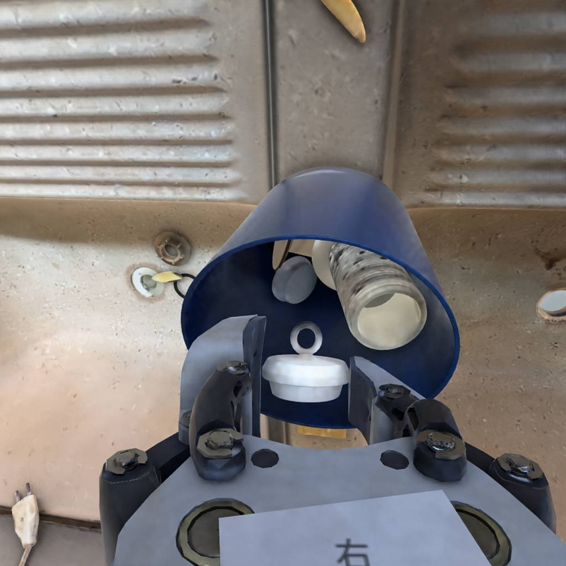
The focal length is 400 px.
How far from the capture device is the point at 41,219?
0.631 meters

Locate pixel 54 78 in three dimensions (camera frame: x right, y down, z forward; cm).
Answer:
(-18.3, -16.4, 32.2)

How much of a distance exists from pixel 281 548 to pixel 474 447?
0.069 meters

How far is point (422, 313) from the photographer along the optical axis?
0.624 feet

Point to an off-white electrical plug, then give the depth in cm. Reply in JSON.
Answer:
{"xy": [25, 522], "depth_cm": 48.8}

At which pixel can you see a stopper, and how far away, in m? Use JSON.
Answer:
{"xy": [324, 372], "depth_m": 0.143}

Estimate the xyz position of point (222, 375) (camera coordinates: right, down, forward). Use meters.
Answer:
(-0.015, 0.023, 0.101)

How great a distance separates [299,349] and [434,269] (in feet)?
1.476

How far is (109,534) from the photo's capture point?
0.247 ft

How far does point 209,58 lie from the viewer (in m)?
0.294

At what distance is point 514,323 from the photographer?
1.945ft

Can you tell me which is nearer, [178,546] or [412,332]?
[178,546]

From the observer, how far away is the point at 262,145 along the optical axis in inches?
13.57

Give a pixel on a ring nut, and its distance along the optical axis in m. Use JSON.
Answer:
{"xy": [183, 251], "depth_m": 0.621}

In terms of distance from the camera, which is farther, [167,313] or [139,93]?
[167,313]

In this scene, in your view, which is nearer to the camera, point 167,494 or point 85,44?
point 167,494

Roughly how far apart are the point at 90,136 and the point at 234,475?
14.50 inches

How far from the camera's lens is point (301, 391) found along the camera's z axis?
5.68 inches

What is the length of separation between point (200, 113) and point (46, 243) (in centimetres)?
46.4

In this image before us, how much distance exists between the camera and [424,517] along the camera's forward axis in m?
0.066
